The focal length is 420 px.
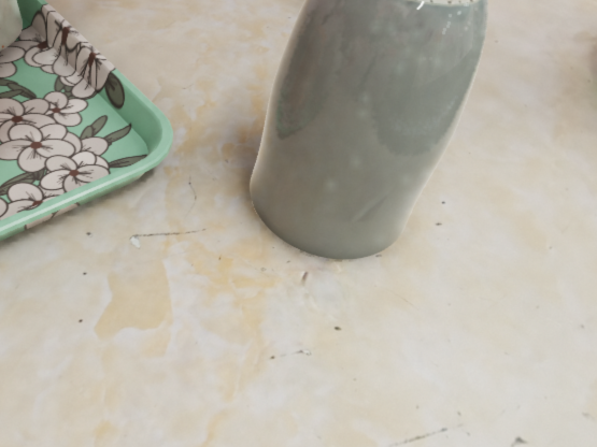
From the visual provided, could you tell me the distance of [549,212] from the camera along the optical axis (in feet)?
0.851

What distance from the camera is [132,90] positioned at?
229 millimetres

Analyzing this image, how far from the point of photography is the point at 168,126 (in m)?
0.216

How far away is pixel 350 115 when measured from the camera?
15.6 centimetres

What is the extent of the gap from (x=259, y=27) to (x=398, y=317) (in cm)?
24.7

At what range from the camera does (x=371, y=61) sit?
146 mm

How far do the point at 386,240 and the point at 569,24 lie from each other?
353mm

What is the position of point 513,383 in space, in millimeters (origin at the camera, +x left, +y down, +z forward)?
(-89, 69, 180)

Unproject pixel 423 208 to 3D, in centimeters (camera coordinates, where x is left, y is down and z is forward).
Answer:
(-6.5, -0.5, 24.1)

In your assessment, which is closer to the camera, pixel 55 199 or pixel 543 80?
pixel 55 199

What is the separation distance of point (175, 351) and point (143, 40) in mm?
229

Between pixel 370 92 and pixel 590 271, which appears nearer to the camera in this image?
pixel 370 92

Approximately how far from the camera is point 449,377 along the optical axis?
0.175 meters

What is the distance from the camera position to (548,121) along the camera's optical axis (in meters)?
0.323

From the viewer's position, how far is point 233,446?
138 mm

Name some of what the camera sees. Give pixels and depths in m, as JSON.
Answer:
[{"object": "gray mug", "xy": [399, 95], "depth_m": 0.151}]

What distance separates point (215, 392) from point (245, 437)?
0.020 m
